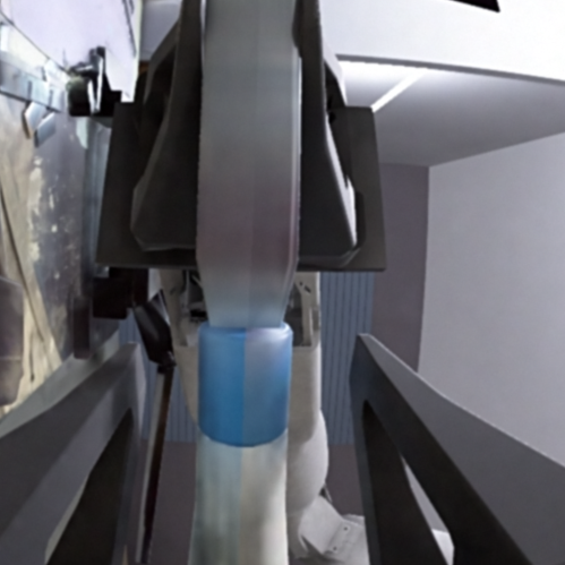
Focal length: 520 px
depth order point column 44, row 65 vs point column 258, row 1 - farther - point column 44, row 65
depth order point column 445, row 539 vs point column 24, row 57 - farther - point column 445, row 539
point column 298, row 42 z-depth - 0.095 m
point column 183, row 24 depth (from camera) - 0.091 m
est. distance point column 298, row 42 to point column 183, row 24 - 0.023 m
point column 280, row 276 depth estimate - 0.103 m
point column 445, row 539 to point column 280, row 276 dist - 0.564 m
